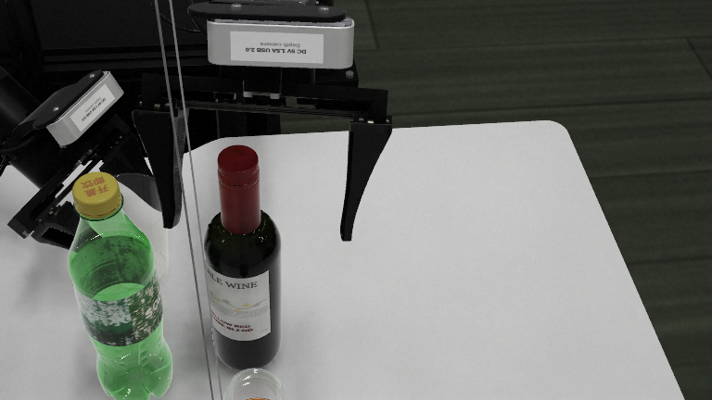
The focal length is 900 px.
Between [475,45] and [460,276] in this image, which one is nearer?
[460,276]

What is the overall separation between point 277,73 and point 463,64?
6.095ft

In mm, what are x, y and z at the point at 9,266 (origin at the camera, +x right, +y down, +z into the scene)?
(-330, 63, 856)

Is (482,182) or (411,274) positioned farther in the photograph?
(482,182)

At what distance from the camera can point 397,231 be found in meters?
0.914

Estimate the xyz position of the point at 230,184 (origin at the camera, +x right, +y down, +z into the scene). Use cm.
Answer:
(-8.9, -1.1, 63.7)

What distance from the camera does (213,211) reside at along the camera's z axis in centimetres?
91.8

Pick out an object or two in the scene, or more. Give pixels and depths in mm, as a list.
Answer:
- green soda bottle (127, 307): 656 mm

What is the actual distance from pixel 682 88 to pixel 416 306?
66.27 inches

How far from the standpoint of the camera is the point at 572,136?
2146mm

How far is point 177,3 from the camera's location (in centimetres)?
117.0

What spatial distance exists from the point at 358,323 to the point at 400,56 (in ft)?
5.123

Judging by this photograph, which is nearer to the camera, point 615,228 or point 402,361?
point 402,361

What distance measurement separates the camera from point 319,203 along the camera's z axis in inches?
36.78

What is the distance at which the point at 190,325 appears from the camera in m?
0.822

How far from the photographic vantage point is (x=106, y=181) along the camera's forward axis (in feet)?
1.987

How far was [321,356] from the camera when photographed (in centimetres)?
80.8

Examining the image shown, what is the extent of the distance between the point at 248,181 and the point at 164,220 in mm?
111
